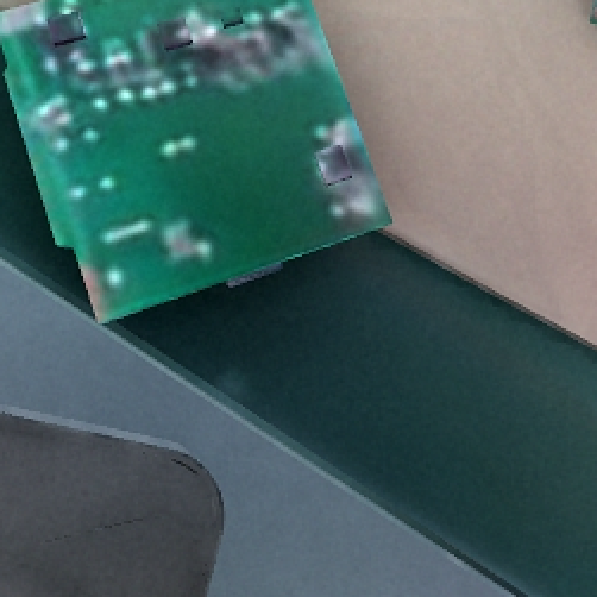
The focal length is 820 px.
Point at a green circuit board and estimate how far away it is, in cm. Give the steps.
Position in the image: (208, 108)
Edge pixels: (35, 173), (339, 80)
Apparent size = sqrt((339 - 35)^2 + (173 - 80)^2) = 318 px
True size: about 4.5 cm
Distance from the camera = focal length * true size / apparent size = 820 * 4.5 / 318 = 11.6 cm
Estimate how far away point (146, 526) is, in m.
0.559
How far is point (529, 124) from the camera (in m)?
0.148
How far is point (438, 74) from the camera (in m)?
0.145
